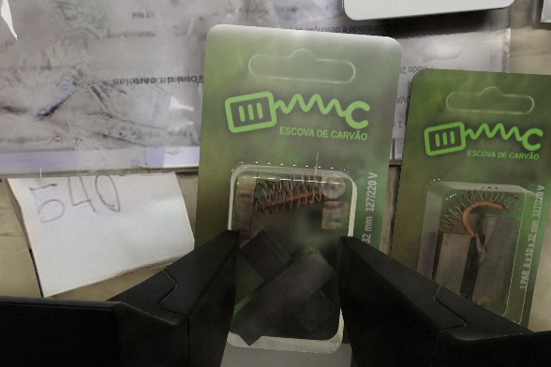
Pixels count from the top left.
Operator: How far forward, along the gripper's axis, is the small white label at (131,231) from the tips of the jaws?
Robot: 34 mm
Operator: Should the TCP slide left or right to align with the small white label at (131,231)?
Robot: Left
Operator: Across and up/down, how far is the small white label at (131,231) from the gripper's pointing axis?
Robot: Left 55 mm and down 11 mm
